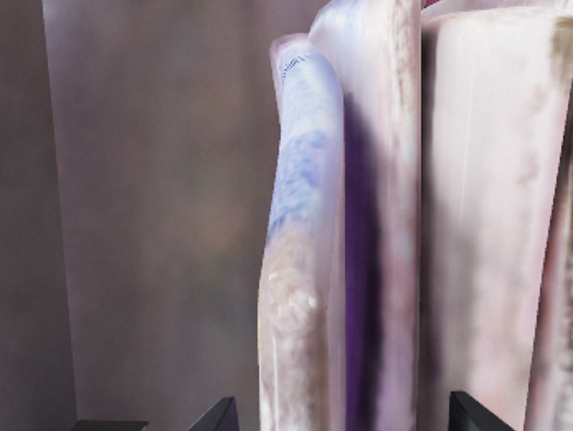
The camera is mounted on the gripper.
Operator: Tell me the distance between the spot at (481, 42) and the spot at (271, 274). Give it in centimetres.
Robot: About 7 centimetres.
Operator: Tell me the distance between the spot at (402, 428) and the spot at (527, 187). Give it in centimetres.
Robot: About 7 centimetres.
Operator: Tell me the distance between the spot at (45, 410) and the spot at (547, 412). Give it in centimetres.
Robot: About 48 centimetres.
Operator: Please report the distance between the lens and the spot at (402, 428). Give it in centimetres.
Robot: 14 centimetres from the camera.
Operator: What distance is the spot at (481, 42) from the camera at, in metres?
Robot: The spot at (481, 42) sits about 0.10 metres away.
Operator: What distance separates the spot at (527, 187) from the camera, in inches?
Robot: Roughly 4 inches from the viewpoint.
